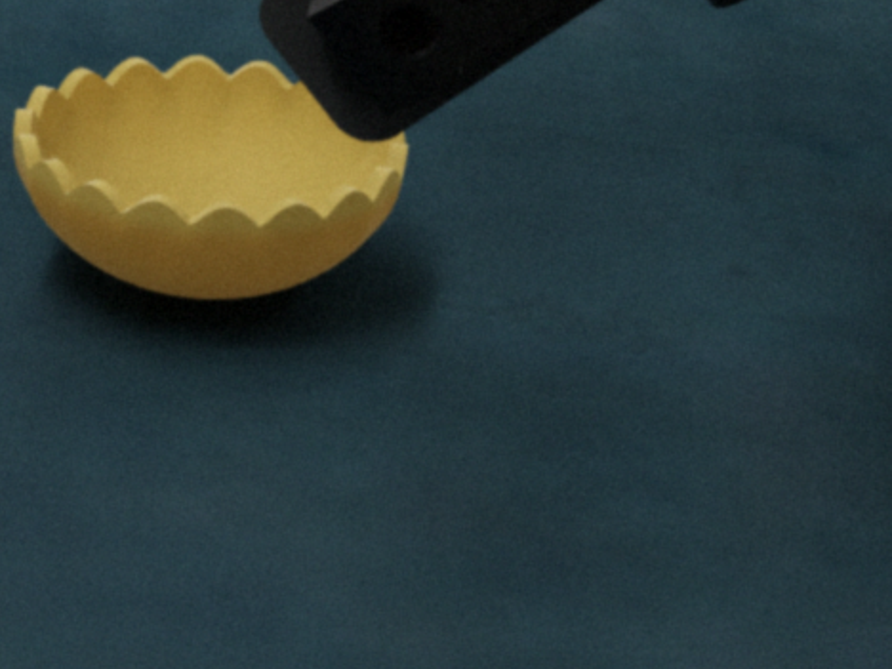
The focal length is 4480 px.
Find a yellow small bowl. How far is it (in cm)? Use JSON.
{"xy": [145, 202], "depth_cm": 52.1}
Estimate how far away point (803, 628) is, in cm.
47.5
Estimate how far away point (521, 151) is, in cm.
59.0
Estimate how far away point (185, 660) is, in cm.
46.1
